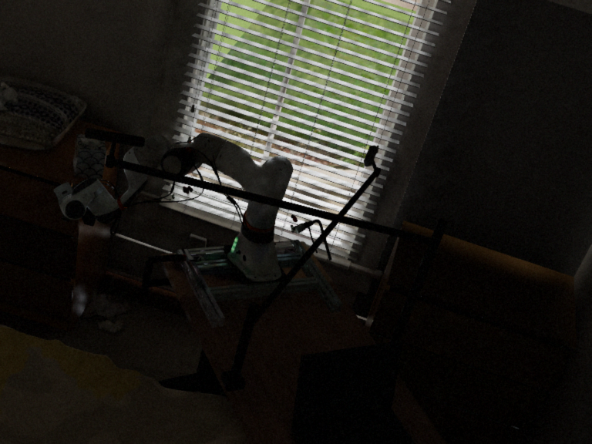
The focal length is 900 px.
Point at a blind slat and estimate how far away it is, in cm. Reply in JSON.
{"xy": [331, 130], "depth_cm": 368.4}
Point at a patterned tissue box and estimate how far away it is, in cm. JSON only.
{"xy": [83, 167], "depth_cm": 358.1}
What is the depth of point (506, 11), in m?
3.328
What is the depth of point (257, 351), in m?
3.000
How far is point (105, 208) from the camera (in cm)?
333.6
